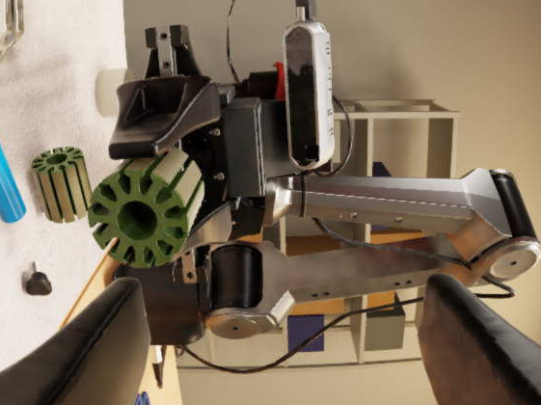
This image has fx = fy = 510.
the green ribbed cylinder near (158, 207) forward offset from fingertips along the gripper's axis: 7 cm
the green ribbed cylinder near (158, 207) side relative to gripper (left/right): left
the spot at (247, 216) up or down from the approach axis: down
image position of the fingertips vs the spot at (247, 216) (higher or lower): lower
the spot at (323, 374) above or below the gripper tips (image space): below
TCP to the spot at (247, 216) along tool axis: 25 cm
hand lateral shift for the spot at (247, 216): left by 2 cm
